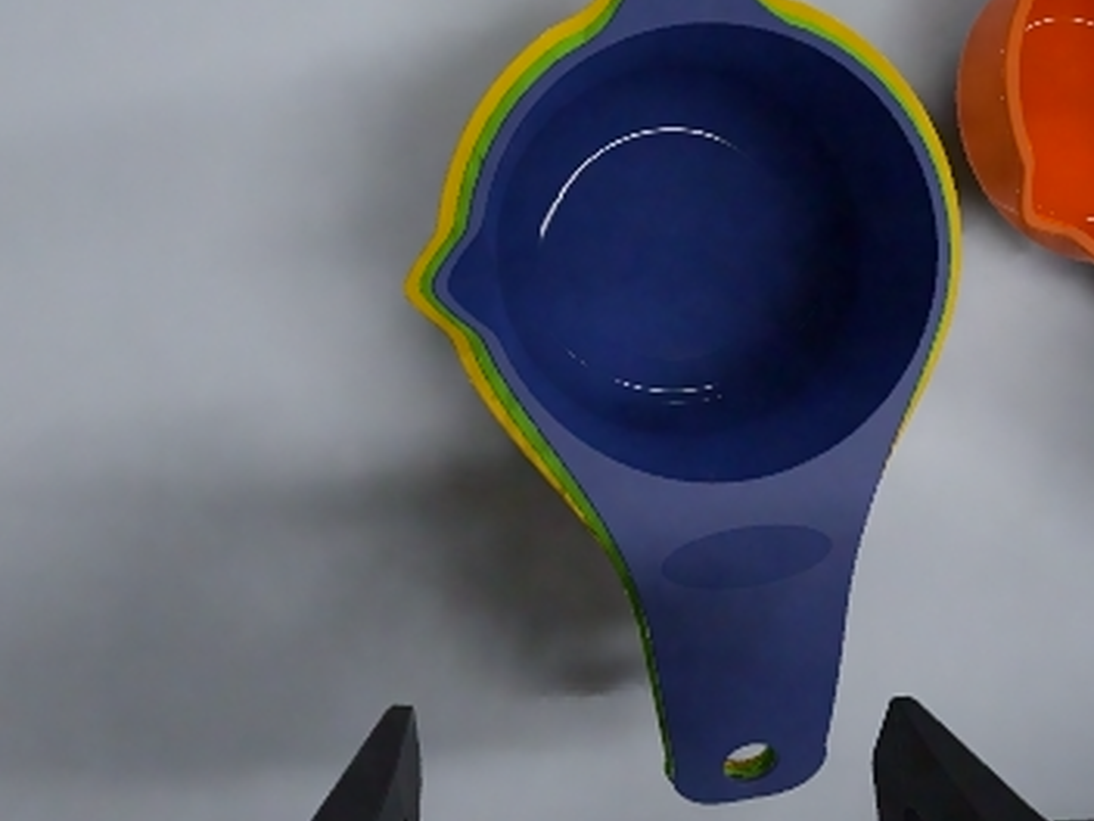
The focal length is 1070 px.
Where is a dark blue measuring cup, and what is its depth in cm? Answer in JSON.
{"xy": [781, 253], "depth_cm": 20.0}
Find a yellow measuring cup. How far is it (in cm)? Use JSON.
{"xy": [467, 362], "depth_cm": 16.4}
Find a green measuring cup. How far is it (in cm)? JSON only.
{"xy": [520, 82], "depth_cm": 15.4}
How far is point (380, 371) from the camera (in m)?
0.217
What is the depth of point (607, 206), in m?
0.198
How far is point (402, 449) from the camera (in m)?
0.221
